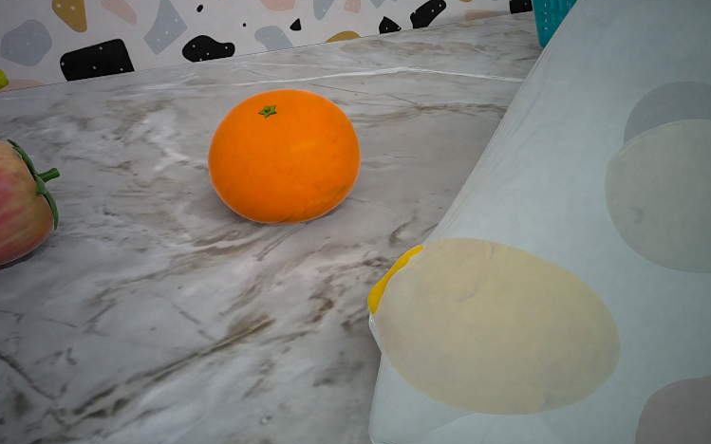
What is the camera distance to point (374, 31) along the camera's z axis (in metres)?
0.745

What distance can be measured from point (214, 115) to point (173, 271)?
203 millimetres

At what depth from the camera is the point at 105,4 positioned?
590mm

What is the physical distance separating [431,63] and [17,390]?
1.472 feet

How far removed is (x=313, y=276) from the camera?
0.305 m

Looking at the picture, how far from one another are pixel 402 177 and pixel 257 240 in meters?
0.101

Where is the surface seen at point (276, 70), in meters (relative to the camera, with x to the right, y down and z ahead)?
(-0.065, -0.124, 0.585)

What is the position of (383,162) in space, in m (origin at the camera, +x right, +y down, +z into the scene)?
(0.017, -0.034, 0.415)

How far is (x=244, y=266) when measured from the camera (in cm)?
31.3

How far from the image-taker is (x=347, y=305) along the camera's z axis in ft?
0.938

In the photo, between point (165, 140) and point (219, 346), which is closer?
point (219, 346)

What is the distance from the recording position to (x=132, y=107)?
502 millimetres

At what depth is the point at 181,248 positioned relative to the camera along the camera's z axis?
32.7 cm

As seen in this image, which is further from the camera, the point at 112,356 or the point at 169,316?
the point at 169,316

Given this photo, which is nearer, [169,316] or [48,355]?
[48,355]

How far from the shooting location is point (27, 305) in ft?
0.939

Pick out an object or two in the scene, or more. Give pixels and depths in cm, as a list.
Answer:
- large orange [292, 137]: 32.6 cm
- yellow lemon [373, 305]: 22.9 cm

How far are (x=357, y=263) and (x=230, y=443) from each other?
0.115 meters
